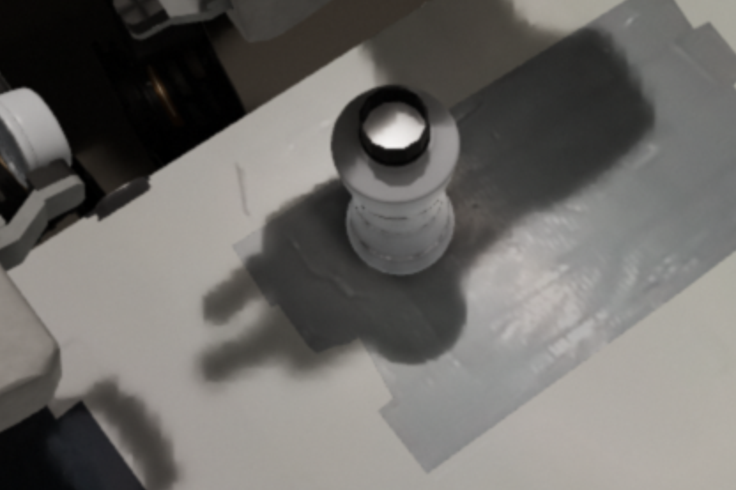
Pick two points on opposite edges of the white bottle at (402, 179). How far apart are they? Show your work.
Real span ≈ 5.5 cm
Endpoints: (341, 179), (451, 179)
Span in the image = 451 − 341 = 110 px
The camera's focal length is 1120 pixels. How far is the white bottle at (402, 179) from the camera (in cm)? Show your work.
Distance from the camera = focal length × real span / span in the image = 1120 × 5.5 / 110 = 56.0 cm
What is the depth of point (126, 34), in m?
0.993
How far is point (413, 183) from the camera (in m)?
0.561
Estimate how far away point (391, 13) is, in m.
1.616
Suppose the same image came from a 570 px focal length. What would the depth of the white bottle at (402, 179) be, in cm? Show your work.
Distance from the camera = focal length × real span / span in the image = 570 × 5.5 / 110 = 28.5 cm
